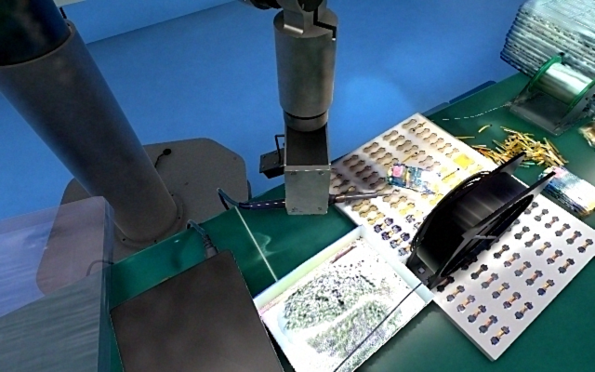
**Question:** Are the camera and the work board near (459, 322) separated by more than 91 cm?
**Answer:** Nope

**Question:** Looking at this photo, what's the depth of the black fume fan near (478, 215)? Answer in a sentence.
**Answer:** Relative to the camera, the black fume fan near (478, 215) sits at a depth of 33.4 cm.

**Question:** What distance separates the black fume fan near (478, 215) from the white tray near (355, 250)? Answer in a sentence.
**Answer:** The straight-line distance between the black fume fan near (478, 215) and the white tray near (355, 250) is 17.2 cm.

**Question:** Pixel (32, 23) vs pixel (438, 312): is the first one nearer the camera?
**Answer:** Nope

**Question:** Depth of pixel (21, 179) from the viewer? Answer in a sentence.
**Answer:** The z-distance from the camera to pixel (21, 179) is 161.7 cm.

